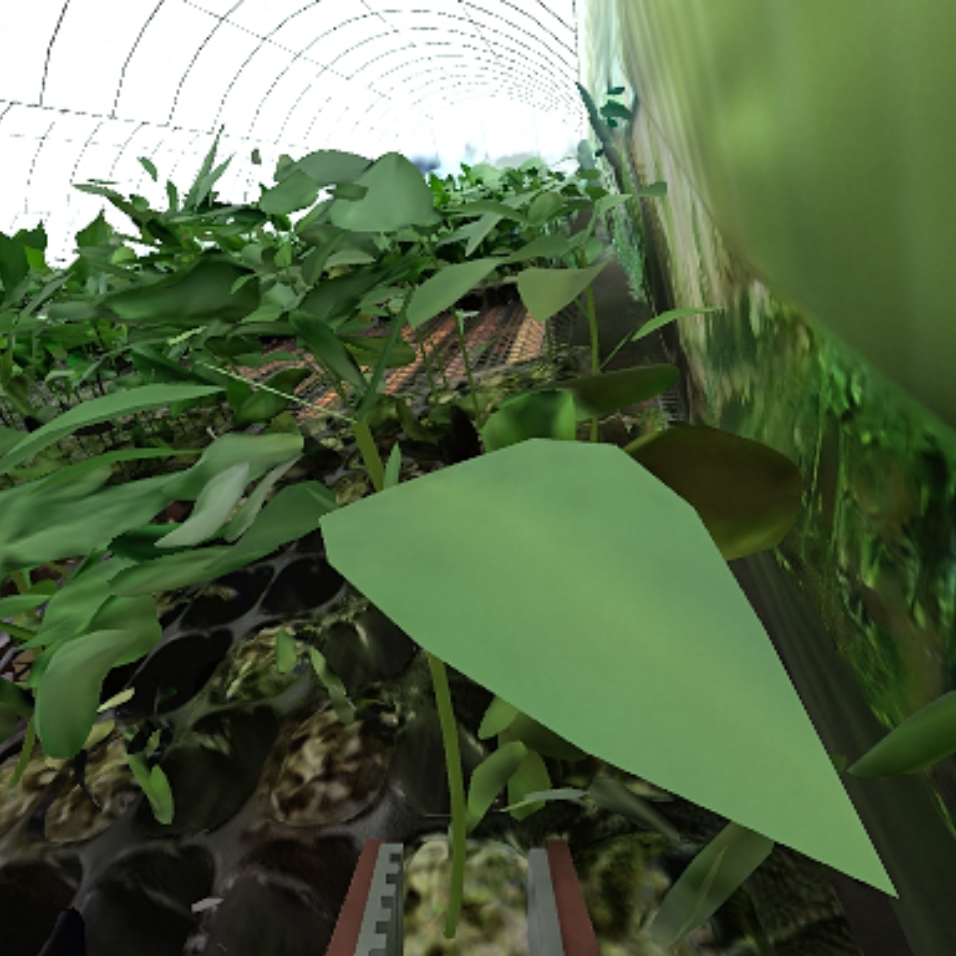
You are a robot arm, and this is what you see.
what's the in-plane offset to the green seedling located at 295,195 from the tool tip's line
No need to be exact. Answer in a sentence.
You'd go 9 centimeters left and 20 centimeters up.
What advance is still needed to bring the fingertips level with the green seedling located at 295,195? No need to be exact. Tell me briefly.
Approx. 17 centimeters.
What's the distance from the claw tips to the spot at pixel 115,942? No need to be exact. Tell me briefly.
12 centimeters away.
What lateral offset do the fingertips have to make up to be aligned with the spot at pixel 394,758? No need to be exact. Tell me briefly.
Roughly 2 centimeters left.
After going 2.3 centimeters forward, am I still short of the spot at pixel 394,758?
yep
